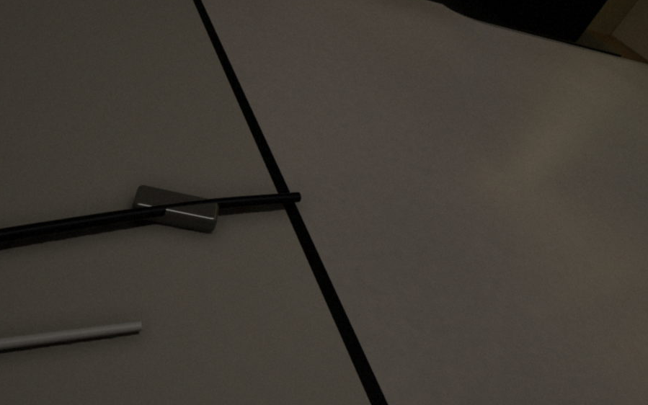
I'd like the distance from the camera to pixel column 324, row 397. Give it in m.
0.148
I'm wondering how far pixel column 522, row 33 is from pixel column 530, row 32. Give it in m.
0.297
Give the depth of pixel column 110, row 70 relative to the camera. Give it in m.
0.232
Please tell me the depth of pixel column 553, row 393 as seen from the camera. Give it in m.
0.182
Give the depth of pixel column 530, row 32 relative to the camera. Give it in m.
0.852
